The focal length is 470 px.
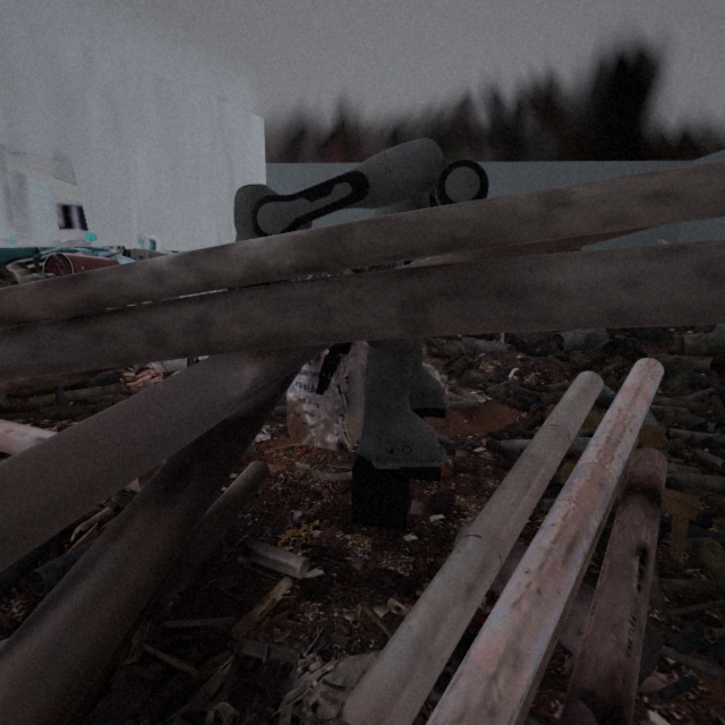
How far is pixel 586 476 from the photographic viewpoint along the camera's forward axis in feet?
2.715

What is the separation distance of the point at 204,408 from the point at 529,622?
54.6 centimetres

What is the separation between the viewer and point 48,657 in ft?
1.762

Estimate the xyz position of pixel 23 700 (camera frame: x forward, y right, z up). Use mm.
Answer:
(501, -362, -361)

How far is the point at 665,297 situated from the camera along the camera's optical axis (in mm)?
592

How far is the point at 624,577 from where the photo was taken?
28.49 inches

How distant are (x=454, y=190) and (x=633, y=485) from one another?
0.697 meters

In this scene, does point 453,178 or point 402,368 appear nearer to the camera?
point 453,178

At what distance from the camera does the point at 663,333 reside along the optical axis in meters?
2.389

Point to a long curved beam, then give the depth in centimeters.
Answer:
(685, 203), 62.2 centimeters

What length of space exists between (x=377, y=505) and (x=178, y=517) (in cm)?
52.8

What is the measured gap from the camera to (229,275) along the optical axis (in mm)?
784

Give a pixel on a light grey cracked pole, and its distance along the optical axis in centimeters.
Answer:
[497,526], 78.6 centimeters

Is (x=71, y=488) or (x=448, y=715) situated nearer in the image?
(x=448, y=715)

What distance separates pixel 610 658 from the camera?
59.7cm

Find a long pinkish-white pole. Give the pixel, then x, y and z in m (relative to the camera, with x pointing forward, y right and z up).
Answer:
(547, 562), at (0.655, 0.259, -0.279)

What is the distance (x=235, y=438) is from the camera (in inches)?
37.16

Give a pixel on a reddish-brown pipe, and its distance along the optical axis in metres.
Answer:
(611, 685), 0.565 metres

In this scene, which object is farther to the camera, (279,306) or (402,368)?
(402,368)

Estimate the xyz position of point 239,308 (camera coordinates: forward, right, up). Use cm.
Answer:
(76.8, -20.1, 8.8)

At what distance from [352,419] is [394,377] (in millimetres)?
500
